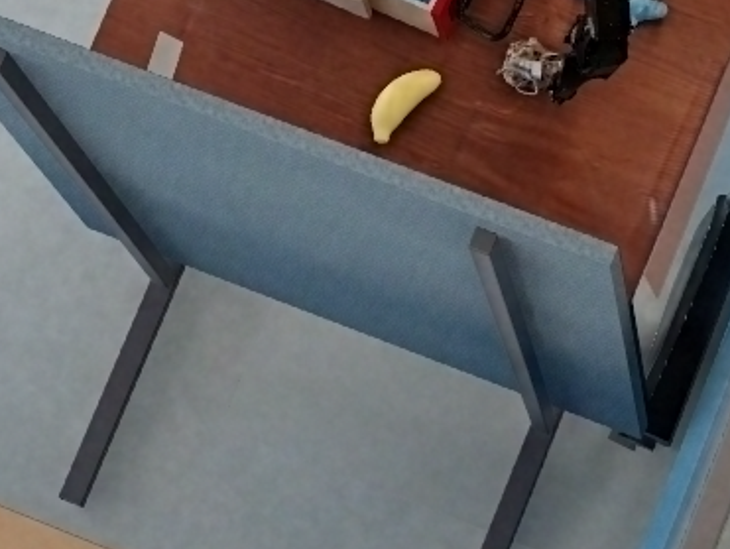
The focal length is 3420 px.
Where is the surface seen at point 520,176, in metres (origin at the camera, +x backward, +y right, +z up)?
(-3.351, 0.153, 0.097)

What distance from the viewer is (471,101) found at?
3.373m

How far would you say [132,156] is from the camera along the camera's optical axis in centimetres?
344.3

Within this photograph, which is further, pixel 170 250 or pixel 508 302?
pixel 170 250

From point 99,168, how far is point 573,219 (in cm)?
55.0

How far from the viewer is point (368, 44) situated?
11.145 ft

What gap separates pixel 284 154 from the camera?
311.5 cm

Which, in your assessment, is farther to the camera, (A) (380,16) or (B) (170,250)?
(B) (170,250)

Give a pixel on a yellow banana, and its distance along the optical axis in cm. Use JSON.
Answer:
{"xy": [420, 81], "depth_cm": 335.4}

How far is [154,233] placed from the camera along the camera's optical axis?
3869mm

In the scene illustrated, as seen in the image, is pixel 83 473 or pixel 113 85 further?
pixel 83 473

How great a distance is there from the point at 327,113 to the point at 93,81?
12.74 inches

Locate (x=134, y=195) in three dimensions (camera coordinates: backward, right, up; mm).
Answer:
(-3673, -247, 85)

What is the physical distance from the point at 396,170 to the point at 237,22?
425 mm

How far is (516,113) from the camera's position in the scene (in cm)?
336.5

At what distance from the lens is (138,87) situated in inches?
121.98

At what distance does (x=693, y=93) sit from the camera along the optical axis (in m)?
3.350

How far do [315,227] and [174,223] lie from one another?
36.7cm
